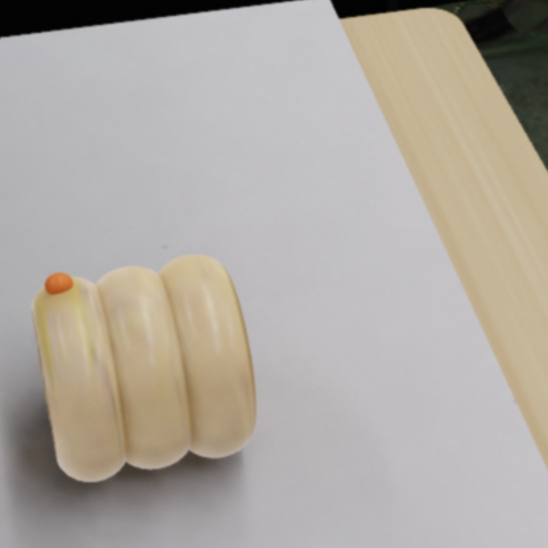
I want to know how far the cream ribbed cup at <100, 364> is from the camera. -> 67 cm
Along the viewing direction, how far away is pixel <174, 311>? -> 69 cm
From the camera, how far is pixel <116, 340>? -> 67 cm
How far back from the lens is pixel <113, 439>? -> 68 cm
